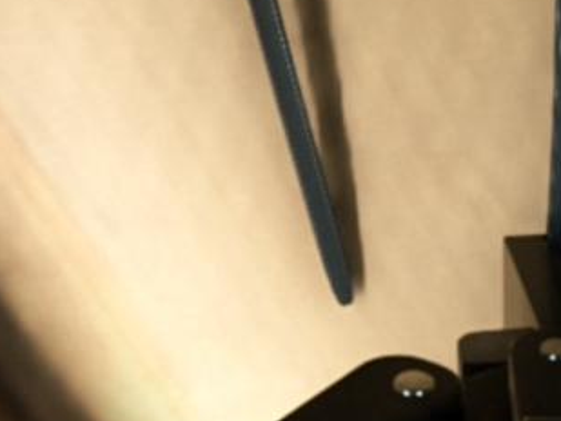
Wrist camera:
* **depth to the surface at 462,9:** 0.176 metres
* **estimated 3D distance, the surface at 100,193 to the surface at 77,64:** 0.025 metres
* **the surface at 483,176 depth estimate:** 0.187 metres
* **the surface at 462,9 to the surface at 433,196 straight line:** 0.035 metres
* **the surface at 97,24 ↔ the surface at 483,176 distance:** 0.076 metres
* **the surface at 77,64 distance to camera:** 0.183 metres
